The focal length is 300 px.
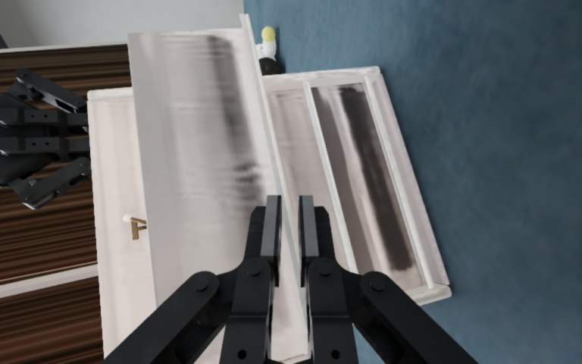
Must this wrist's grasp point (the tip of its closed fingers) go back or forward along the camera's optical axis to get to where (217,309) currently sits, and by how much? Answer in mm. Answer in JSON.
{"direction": "back", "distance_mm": 39}

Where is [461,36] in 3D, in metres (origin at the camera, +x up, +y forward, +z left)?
(0.093, 0.195, -0.109)

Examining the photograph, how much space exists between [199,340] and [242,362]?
35 millimetres

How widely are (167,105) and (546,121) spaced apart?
19.8 centimetres

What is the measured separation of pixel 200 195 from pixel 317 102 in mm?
159

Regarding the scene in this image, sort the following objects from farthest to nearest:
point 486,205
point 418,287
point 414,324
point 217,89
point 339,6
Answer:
1. point 339,6
2. point 418,287
3. point 486,205
4. point 217,89
5. point 414,324

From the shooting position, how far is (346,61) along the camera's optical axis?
1.156 feet

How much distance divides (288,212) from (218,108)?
7.3cm

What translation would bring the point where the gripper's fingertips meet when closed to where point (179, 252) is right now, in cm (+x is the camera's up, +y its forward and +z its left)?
(-1.7, 0.3, 5.4)

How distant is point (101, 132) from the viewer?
225 millimetres

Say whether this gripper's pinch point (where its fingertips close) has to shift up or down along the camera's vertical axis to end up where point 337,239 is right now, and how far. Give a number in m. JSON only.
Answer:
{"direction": "down", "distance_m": 0.028}

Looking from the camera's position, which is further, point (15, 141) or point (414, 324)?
point (15, 141)

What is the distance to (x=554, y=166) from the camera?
0.154 metres

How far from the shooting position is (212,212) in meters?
0.158

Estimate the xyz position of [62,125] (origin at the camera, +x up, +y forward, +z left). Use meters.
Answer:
(0.051, 0.278, 0.208)

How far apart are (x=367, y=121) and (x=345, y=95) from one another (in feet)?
0.105

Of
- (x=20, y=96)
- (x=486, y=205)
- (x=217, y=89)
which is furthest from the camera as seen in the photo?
(x=20, y=96)

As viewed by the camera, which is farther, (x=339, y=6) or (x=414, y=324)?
(x=339, y=6)

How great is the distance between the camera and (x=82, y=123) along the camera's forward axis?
0.284 metres

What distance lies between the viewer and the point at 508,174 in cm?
17.9

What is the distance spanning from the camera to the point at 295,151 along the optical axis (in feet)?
0.853

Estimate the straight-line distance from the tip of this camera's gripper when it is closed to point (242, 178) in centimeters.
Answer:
3.7

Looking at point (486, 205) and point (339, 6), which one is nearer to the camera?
point (486, 205)

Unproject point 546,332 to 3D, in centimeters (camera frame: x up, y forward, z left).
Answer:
(-8.5, 17.2, -14.4)

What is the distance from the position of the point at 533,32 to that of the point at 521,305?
153 mm

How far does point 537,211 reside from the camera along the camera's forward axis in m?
0.165

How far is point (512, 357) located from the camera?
7.74 inches
